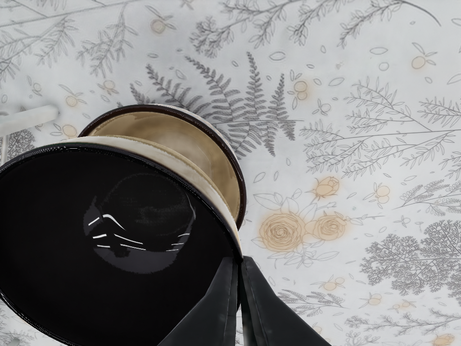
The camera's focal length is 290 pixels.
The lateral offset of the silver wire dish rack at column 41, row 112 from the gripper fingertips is 138 millimeters left.
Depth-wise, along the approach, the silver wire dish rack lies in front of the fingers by 115 millimeters.
